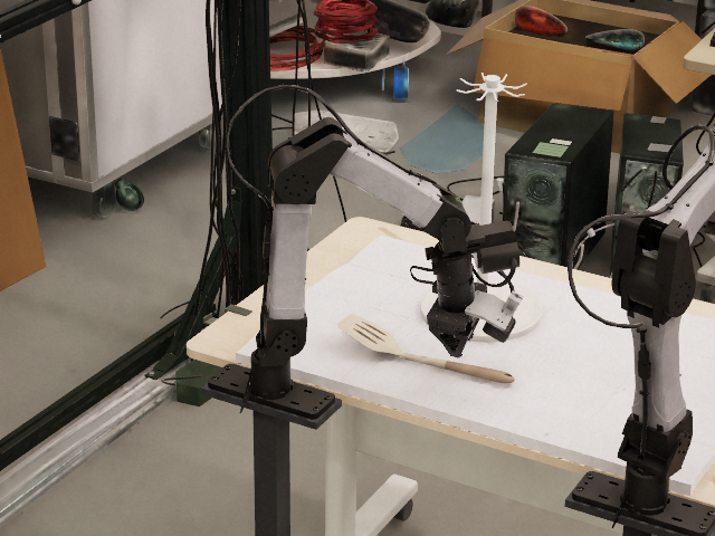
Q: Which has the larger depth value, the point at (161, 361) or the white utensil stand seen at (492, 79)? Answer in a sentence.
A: I'd go with the point at (161, 361).
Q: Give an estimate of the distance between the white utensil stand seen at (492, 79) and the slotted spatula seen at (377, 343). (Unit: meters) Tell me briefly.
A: Around 0.47 m, point to point.
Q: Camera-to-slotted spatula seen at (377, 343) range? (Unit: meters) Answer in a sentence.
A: It's 2.93 m away.
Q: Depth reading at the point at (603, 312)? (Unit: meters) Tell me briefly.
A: 3.08 m.
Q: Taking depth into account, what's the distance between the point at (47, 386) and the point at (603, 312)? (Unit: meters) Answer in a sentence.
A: That's roughly 1.52 m.
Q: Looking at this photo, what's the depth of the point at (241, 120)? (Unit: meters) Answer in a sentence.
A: The depth is 4.10 m.
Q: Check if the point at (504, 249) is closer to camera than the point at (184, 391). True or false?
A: True
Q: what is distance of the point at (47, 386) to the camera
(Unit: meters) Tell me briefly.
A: Roughly 4.09 m.
